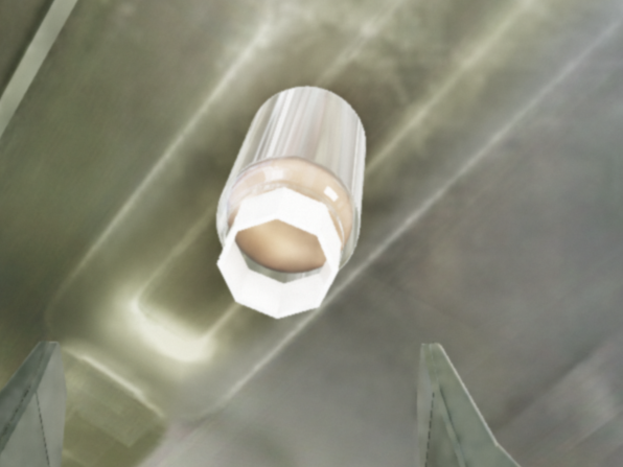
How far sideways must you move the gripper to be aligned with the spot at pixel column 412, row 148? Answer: right 5.1 cm
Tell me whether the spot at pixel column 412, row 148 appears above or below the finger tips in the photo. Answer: above
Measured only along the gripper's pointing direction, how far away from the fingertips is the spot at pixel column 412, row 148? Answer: 15.5 cm
